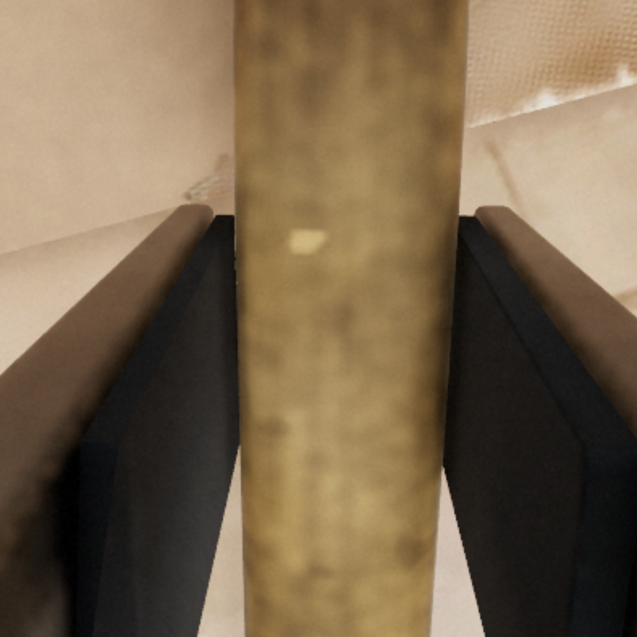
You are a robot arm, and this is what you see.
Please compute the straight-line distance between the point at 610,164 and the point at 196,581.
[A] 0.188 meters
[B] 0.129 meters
[B]
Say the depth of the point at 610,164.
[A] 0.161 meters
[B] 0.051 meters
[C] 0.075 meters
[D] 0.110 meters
[A]
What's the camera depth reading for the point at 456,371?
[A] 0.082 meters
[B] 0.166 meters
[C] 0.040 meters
[A]
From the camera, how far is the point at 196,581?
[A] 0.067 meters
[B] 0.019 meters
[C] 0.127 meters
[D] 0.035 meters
[A]
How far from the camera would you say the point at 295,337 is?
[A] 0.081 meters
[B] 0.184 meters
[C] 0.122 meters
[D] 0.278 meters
[A]
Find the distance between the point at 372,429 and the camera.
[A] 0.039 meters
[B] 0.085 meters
[B]
